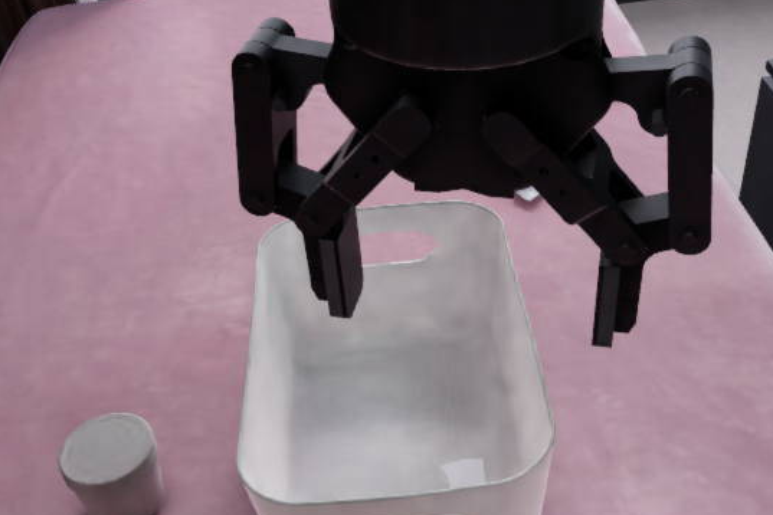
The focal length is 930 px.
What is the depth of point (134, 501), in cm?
55.5
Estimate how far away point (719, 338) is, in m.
0.660
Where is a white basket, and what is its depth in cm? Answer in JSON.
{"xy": [354, 445], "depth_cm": 60.5}
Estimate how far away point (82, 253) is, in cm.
79.2
